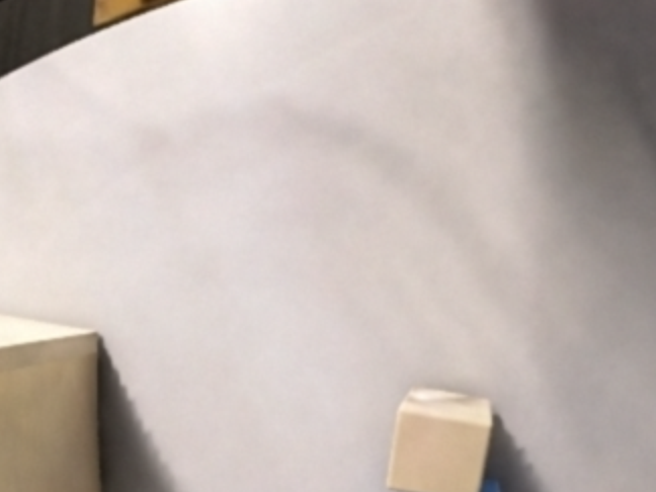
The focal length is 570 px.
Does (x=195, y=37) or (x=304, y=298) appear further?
(x=195, y=37)

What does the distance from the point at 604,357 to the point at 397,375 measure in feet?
0.259

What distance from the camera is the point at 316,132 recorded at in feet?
0.736

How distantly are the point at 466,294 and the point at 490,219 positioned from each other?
1.16 inches

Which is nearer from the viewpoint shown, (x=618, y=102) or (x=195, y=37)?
(x=618, y=102)

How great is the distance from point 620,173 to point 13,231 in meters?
0.281

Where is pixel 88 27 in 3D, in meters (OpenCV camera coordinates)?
(-0.762, -0.675, 1.581)

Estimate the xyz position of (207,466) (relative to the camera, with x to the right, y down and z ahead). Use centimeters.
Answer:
(-5.5, 9.1, 22.8)

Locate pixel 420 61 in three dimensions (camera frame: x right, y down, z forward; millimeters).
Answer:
(33, -73, 216)

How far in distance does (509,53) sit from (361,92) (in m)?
0.059

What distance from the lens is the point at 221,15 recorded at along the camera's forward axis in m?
0.242

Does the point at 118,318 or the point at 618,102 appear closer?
the point at 618,102

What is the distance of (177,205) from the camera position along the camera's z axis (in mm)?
239

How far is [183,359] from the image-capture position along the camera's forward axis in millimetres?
233

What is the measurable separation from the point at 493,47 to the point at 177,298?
162 mm

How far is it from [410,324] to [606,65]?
0.128 meters

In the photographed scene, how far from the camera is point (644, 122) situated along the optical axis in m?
0.191

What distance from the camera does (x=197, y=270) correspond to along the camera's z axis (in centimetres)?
23.4

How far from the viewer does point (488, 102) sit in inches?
8.17

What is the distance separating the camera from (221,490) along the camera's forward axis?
0.225m

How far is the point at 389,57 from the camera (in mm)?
219
